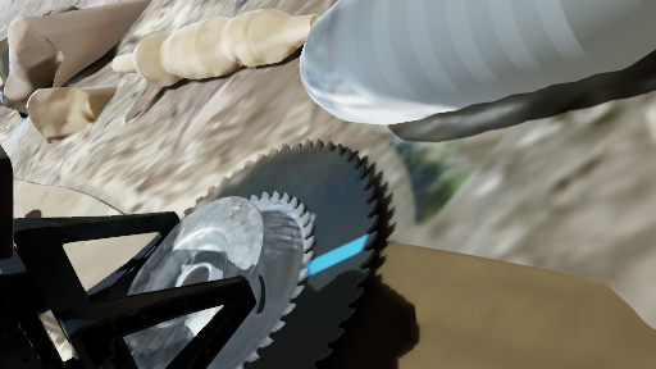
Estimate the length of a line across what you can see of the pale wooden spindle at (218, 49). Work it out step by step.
Real size ~ 3.6 cm
Edge pixels: (211, 18), (224, 74)
Size in the image = sqrt((224 - 211)**2 + (74 - 18)**2) = 57 px
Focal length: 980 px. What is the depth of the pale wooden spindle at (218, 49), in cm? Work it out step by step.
Distance from the camera = focal length * real size / size in the image = 980 * 3.6 / 57 = 61.9 cm
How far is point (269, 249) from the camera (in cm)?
45.7
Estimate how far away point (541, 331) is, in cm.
32.9
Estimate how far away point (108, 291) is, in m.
0.493
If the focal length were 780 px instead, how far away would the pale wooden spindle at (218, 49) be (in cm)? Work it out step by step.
Distance from the camera = focal length * real size / size in the image = 780 * 3.6 / 57 = 49.3 cm
